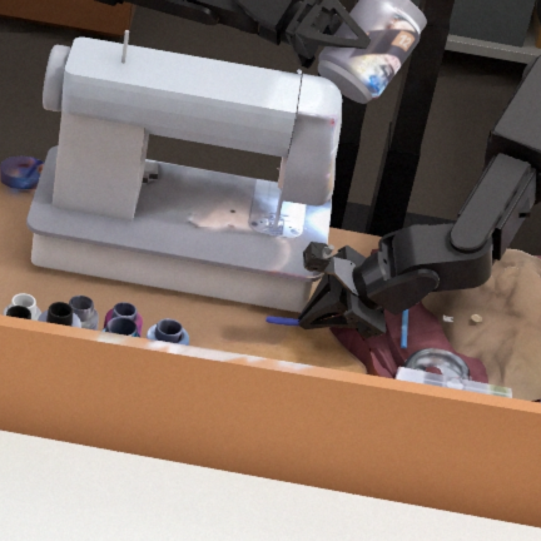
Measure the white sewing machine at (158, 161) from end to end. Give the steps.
True span ≈ 33.8 cm
Endpoints: (59, 144), (333, 192)
Span in pixels = √((333 - 59)² + (192 - 144)²) = 278 px
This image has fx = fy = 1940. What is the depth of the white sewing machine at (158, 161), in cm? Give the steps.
Depth = focal length · true span / span in pixels = 1940 · 33.8 / 278 = 235.9 cm
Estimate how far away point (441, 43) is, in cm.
285.0
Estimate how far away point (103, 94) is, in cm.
228.9
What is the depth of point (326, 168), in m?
2.322
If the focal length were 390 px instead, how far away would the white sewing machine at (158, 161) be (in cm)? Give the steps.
Depth = focal length · true span / span in pixels = 390 · 33.8 / 278 = 47.4 cm
